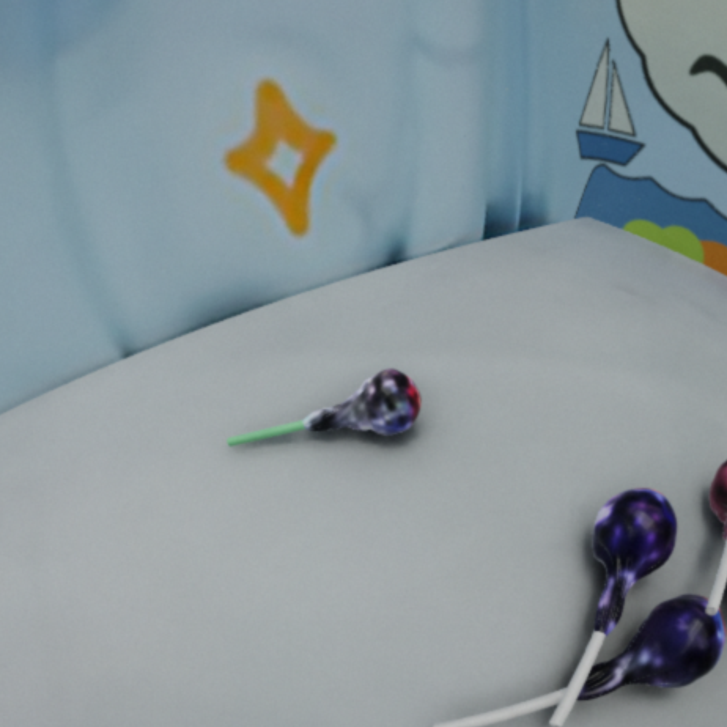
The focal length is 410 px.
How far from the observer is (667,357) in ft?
0.602

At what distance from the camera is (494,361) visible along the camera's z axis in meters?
0.188

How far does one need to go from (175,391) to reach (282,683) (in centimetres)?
13.8

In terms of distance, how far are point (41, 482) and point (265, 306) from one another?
0.523 ft

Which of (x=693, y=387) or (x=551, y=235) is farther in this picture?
(x=551, y=235)

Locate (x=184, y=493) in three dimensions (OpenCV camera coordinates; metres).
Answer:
(-0.065, 0.047, 0.133)

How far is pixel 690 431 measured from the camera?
14.0 cm

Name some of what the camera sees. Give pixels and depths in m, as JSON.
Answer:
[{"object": "purple lollipop", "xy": [642, 523], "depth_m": 0.086}]

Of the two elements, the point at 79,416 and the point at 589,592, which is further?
the point at 79,416

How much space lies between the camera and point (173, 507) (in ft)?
0.421

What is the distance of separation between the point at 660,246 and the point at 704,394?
25.5 cm

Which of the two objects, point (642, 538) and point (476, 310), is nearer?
point (642, 538)

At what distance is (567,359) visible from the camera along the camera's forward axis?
186mm

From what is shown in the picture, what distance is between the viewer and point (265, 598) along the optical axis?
0.103m

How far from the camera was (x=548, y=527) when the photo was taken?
0.116m

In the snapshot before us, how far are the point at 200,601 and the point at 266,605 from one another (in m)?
0.021

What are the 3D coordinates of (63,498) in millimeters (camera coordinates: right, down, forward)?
(-122, 54, 128)

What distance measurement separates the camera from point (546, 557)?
0.352 ft
